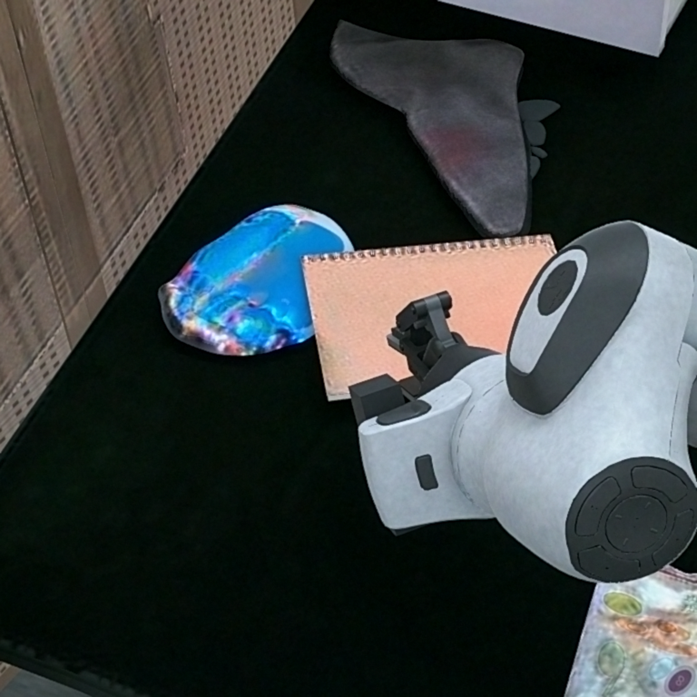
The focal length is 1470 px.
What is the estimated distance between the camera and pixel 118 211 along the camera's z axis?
1.568m

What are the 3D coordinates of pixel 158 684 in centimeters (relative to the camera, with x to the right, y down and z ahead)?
(-12.6, 22.3, 97.6)

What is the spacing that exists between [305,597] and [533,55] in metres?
0.609

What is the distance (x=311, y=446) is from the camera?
3.596 feet

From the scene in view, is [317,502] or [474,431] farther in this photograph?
[317,502]

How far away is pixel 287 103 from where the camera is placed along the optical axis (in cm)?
135.3

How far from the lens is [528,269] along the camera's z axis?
118.5cm

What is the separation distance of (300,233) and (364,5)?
339 mm

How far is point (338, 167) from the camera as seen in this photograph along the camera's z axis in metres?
1.292

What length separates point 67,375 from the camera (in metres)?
1.156

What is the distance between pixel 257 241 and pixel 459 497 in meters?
0.426

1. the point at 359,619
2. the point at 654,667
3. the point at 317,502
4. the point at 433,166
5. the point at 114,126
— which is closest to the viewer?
the point at 654,667

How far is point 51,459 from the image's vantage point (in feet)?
3.619

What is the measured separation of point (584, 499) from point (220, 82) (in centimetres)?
109.7

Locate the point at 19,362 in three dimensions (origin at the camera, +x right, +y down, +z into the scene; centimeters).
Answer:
(-33.7, 1.4, 150.6)

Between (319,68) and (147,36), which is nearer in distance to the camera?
(319,68)

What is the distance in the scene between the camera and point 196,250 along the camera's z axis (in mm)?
1237
